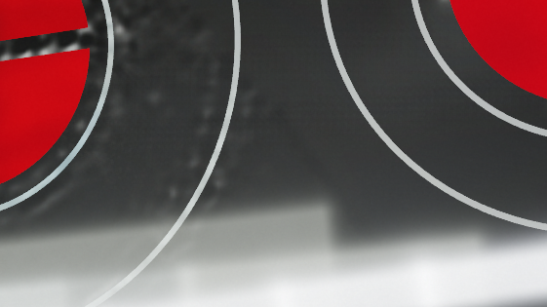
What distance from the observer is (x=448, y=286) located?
189 mm

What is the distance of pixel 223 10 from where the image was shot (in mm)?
204

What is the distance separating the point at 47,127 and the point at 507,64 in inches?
3.19

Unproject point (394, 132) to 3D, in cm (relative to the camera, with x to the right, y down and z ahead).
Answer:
(2.0, -0.4, 19.5)

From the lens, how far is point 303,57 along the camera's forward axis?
0.655 ft

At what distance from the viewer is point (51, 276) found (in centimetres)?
20.2

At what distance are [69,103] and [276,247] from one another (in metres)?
0.05

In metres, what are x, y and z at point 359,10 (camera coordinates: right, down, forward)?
(0.015, -0.024, 0.199)

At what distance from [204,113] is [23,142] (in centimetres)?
3.4

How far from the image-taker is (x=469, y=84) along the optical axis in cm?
19.4

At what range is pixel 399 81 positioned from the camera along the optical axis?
19.6 centimetres

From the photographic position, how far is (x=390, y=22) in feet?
0.65

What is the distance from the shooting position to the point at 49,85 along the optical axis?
20.7 centimetres

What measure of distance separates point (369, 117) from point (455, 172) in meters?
0.02

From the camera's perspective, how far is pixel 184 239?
0.651ft

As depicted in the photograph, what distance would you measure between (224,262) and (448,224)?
0.125ft

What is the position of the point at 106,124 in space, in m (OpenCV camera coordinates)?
(-0.030, -0.005, 0.204)
